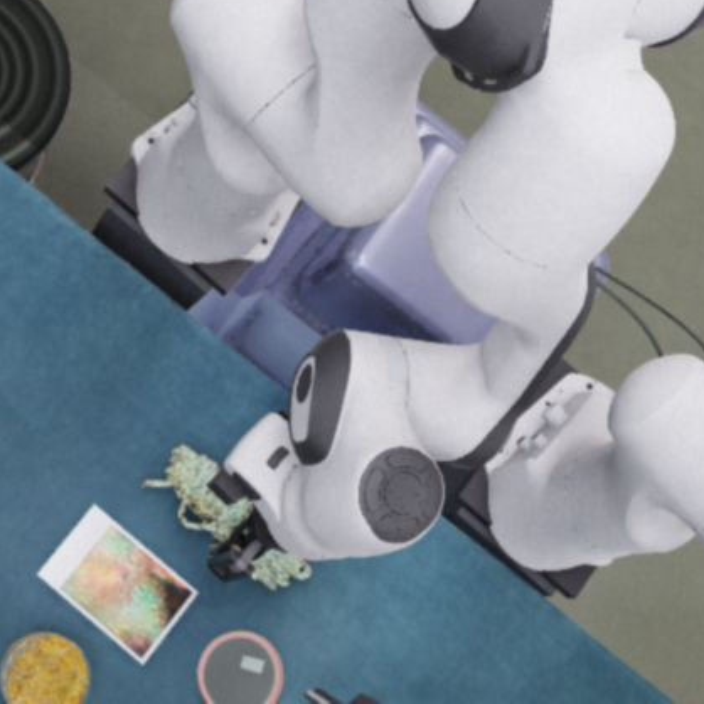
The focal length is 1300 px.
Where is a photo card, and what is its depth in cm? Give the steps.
Location: (105, 580)
Opposite edges: (65, 539), (170, 628)
Apparent span = sqrt((170 - 65)^2 + (628 - 539)^2) = 138 px
True span: about 13.8 cm
Depth = focal length * true span / apparent span = 1300 * 13.8 / 138 = 130.0 cm
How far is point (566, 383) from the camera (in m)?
1.445
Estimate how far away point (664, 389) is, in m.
1.060
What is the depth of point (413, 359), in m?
1.025
